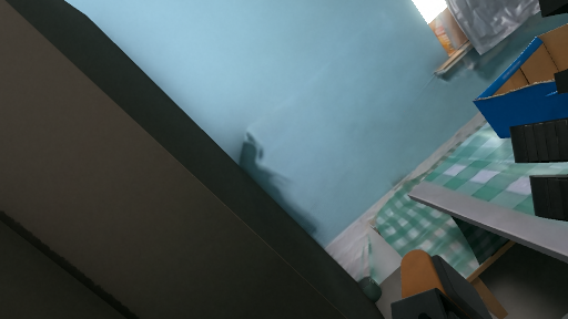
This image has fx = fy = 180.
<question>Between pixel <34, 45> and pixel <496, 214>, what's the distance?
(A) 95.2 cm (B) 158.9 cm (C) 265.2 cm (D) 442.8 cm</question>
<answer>A</answer>
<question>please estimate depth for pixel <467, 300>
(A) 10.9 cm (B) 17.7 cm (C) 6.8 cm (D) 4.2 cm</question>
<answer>C</answer>
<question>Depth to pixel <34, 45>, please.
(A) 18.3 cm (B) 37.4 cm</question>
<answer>B</answer>
